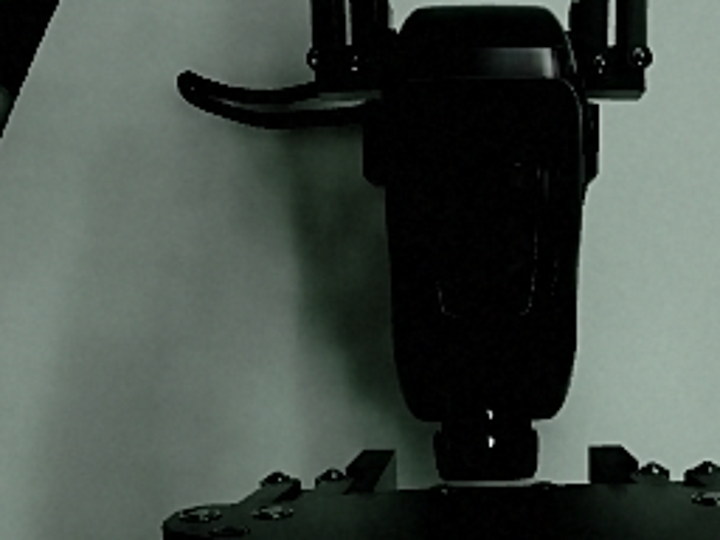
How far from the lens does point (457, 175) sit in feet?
0.554

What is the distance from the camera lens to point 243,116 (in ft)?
1.130

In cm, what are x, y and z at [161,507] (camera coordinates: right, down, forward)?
(-5.7, 6.6, 22.8)

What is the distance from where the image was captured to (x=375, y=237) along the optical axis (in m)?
0.291

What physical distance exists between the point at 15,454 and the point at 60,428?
0.017 meters

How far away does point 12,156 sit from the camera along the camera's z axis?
35.4cm

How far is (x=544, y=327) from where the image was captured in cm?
18.8

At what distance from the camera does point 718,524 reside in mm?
92

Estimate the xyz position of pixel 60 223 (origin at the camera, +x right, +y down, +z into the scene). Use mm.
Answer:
(-117, -18, 317)

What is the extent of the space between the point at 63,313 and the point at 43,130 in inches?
4.63

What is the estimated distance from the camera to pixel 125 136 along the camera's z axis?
13.83 inches

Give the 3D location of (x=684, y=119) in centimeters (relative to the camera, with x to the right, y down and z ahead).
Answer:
(12.9, -6.2, 32.0)

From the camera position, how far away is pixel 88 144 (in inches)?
13.81

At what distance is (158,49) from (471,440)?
0.913 ft

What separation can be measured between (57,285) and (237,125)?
0.332 feet

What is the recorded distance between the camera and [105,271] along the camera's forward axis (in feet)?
0.971
